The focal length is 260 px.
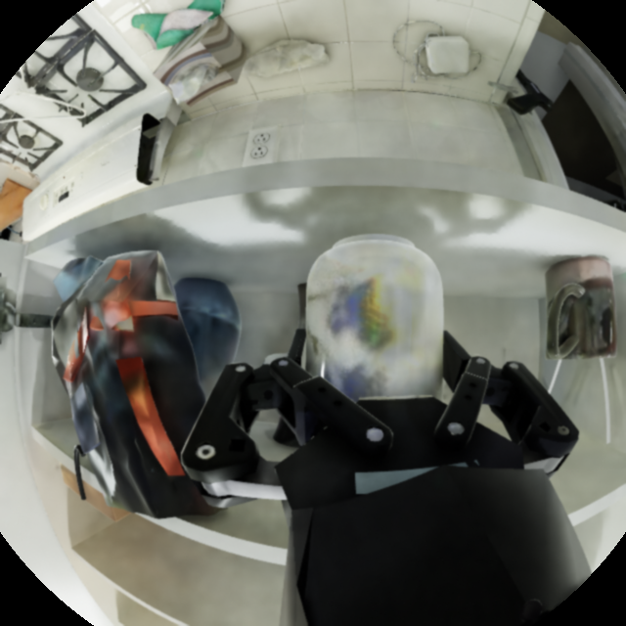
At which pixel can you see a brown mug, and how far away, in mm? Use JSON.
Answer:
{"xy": [591, 282], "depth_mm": 132}

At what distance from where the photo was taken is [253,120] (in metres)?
0.472

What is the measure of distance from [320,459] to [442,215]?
0.140 meters

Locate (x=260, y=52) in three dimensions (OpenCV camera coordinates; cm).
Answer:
(-10.3, -51.2, 32.8)

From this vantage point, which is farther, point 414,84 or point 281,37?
point 414,84

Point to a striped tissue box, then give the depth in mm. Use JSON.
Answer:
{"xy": [222, 54], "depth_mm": 264}

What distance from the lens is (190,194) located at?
129mm

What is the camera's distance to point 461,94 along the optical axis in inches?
15.24

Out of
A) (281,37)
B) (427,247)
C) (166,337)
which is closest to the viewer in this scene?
(166,337)

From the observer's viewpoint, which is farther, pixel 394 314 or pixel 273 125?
pixel 273 125

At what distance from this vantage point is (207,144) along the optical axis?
1.596ft

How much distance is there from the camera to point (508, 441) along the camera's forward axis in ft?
0.217

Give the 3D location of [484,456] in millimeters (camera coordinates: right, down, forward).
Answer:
(53, 45, 61)

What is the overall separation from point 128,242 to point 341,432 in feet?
0.712

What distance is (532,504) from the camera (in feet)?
0.090

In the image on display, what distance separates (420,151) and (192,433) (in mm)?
535

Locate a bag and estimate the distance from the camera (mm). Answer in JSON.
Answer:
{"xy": [138, 349], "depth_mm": 123}

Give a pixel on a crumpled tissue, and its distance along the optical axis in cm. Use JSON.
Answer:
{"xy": [287, 61], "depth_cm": 34.4}

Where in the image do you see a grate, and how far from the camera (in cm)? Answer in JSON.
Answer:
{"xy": [132, 74], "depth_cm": 31.3}

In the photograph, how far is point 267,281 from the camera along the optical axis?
32.6 cm

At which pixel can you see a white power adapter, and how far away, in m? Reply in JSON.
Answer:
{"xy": [456, 59], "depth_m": 0.276}

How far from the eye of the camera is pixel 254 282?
333mm

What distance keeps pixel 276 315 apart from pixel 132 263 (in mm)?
269
